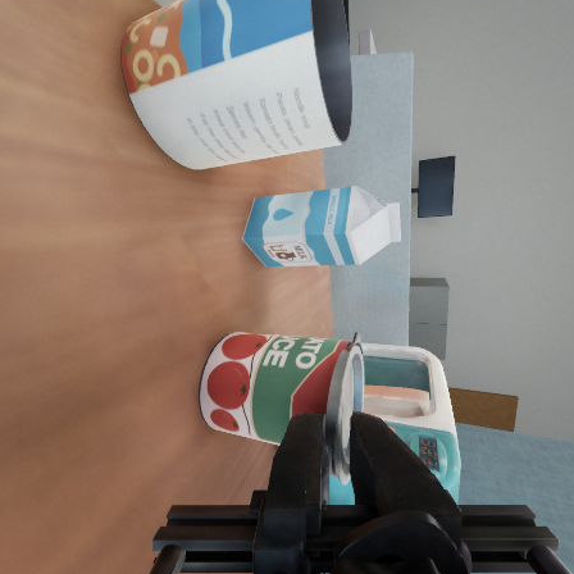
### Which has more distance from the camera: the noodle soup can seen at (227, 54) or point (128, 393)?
Point (128, 393)

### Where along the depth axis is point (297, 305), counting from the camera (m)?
Around 0.287 m

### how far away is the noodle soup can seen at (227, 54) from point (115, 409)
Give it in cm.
Around 14.0 cm

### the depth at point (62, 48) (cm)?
Around 9.9 cm

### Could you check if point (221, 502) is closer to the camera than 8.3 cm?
No

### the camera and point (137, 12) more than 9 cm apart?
Yes

